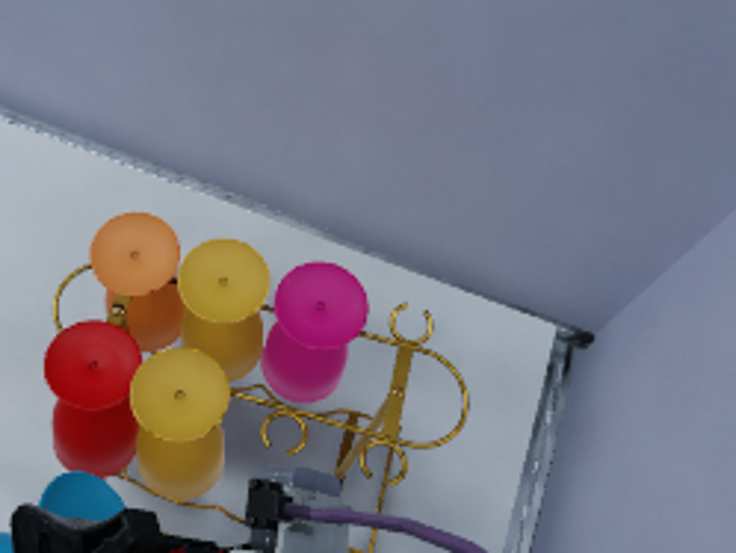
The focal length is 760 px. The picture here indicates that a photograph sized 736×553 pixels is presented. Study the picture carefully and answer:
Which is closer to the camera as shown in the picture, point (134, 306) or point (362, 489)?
point (134, 306)

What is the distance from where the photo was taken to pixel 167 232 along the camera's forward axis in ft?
2.008

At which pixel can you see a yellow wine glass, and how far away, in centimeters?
(193, 462), 61.9 centimeters

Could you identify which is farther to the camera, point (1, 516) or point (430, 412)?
point (430, 412)

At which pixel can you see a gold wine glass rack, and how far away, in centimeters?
(409, 347), 61.7 centimeters

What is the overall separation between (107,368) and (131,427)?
9.9 centimetres

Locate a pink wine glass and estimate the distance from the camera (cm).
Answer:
[329,320], 61.0 cm

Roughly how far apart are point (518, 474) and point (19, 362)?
0.612m

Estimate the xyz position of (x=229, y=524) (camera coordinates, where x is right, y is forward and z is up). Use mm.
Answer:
(-159, 841, -279)

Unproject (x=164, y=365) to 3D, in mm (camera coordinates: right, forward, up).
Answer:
(-158, 564, -69)

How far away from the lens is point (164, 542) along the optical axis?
0.339 m

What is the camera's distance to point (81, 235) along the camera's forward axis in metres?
0.975

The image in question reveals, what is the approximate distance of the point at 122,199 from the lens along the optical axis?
3.327 ft

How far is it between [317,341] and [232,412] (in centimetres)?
34.8

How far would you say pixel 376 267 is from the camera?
1.039 metres

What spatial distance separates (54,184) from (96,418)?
0.522 meters

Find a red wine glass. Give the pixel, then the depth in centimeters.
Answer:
(93,353), 55.8 centimeters

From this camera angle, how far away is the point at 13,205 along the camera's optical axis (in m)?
0.976

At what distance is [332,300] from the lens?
2.025 feet

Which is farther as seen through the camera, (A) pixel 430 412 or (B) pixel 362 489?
(A) pixel 430 412

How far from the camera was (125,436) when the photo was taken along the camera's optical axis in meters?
0.629
